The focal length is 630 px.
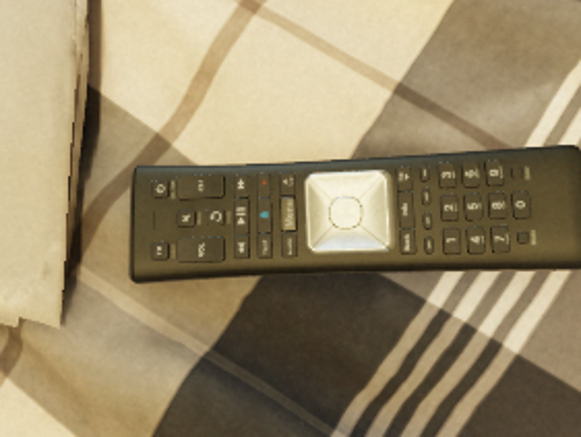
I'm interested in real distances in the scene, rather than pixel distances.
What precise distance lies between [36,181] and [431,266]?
0.550ft

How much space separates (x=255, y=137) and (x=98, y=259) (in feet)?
0.302

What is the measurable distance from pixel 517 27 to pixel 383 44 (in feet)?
0.195

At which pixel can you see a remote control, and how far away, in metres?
(292, 230), 0.257 metres

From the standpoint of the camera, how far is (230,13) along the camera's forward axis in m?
0.294

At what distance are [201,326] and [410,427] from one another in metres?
0.100

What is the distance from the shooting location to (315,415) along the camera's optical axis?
26.8cm

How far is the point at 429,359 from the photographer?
0.891 feet

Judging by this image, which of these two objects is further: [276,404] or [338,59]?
[338,59]

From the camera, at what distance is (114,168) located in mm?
293

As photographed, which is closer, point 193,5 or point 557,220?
point 557,220

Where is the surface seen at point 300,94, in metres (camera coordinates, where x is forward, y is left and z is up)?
(0.288, -0.004, 0.056)

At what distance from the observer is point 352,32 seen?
0.298 m

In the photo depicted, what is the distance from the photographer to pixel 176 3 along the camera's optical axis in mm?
296

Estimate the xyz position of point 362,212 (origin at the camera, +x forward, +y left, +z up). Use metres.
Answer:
(0.259, -0.029, 0.003)

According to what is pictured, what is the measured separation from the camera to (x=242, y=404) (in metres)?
0.258

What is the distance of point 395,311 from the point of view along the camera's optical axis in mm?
270

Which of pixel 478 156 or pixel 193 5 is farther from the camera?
pixel 193 5
